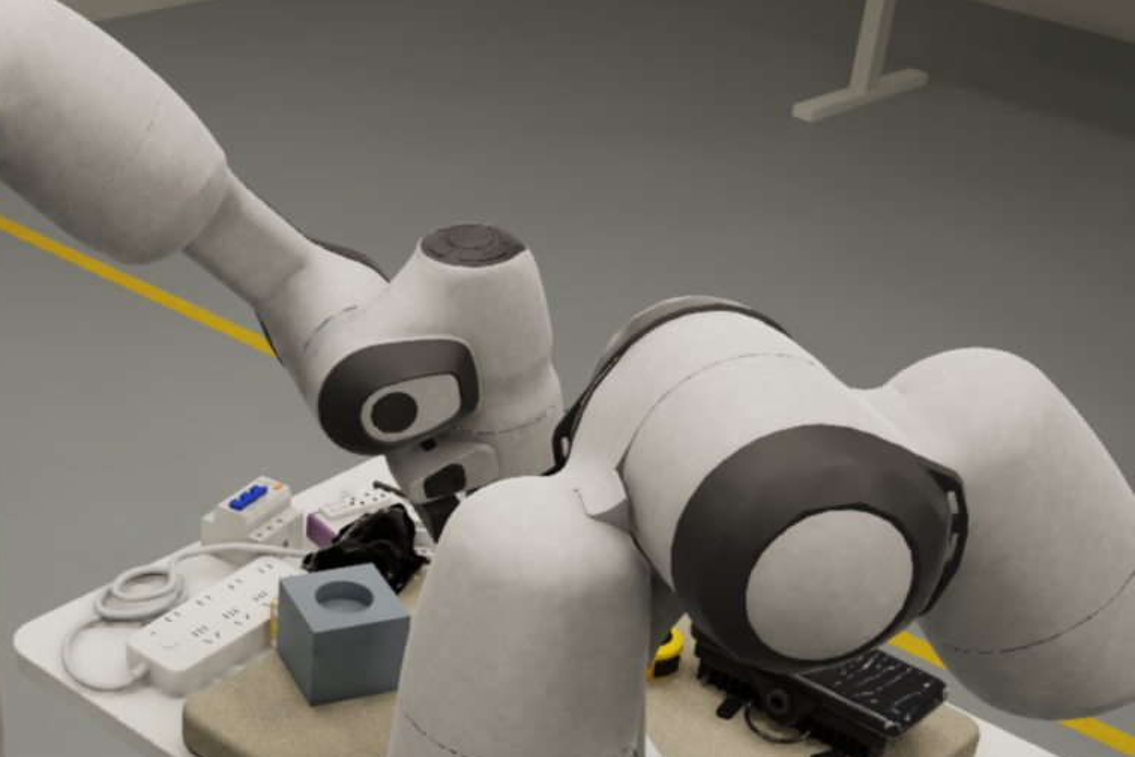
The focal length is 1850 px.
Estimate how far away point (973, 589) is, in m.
0.797
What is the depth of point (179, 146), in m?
1.103
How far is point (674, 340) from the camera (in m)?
0.809
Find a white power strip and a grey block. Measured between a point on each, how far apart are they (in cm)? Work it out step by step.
White power strip: pixel (182, 631), depth ≈ 175.3 cm
Grey block: pixel (343, 607), depth ≈ 166.7 cm
Difference across the image ≈ 15.5 cm
Depth difference = 175.3 − 166.7 = 8.6 cm
Straight-line distance = √(difference across the image² + depth difference²) = √(15.5² + 8.6²) = 17.7 cm
